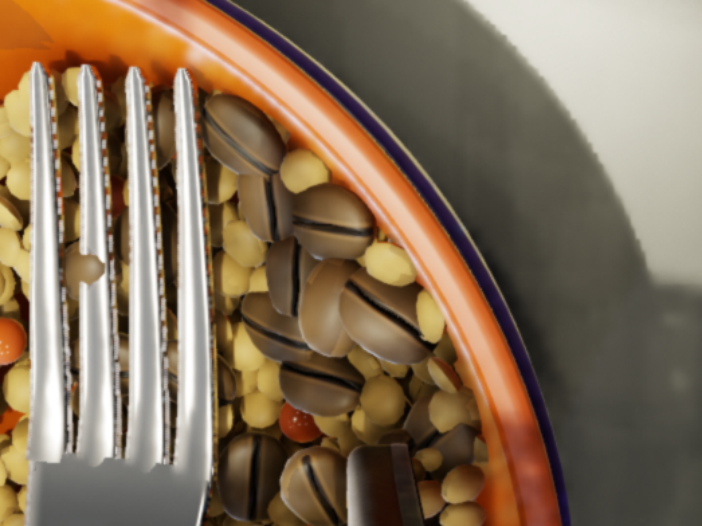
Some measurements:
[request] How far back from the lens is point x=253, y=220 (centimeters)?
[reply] 18.7 cm
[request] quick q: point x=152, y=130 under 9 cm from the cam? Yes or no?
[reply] No
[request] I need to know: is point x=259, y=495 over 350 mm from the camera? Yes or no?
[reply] No
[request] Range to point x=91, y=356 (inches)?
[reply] 7.7 in
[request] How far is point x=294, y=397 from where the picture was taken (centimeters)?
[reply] 19.0 cm
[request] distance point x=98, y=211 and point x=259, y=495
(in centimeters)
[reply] 4.1 cm
